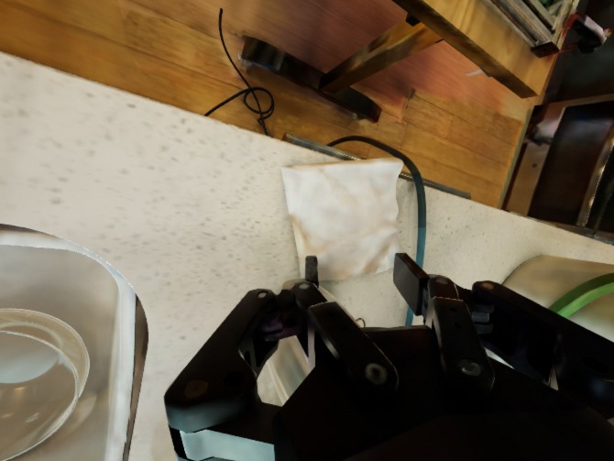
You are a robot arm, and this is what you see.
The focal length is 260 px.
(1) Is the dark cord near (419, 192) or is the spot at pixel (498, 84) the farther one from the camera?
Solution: The spot at pixel (498, 84) is farther.
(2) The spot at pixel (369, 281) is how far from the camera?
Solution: Somewhere near 29.7 cm.
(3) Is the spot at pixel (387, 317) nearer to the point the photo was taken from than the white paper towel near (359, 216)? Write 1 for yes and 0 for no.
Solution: 0
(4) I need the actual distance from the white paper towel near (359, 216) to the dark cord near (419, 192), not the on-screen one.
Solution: Somewhere around 7.1 cm.
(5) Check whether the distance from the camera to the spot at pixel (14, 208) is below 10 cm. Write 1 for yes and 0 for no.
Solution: 0
